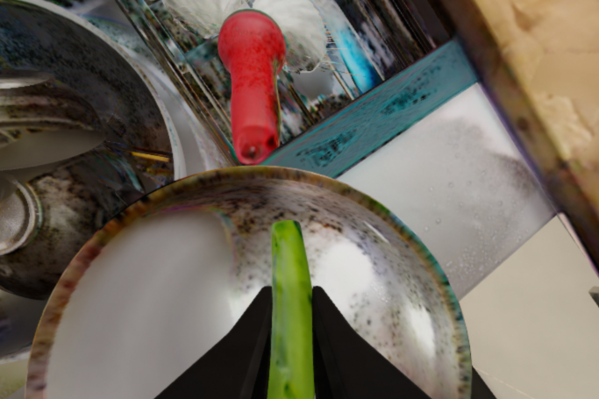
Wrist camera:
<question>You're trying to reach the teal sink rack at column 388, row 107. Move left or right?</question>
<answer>right</answer>
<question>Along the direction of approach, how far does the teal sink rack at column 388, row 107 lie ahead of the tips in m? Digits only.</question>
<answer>0.123</answer>
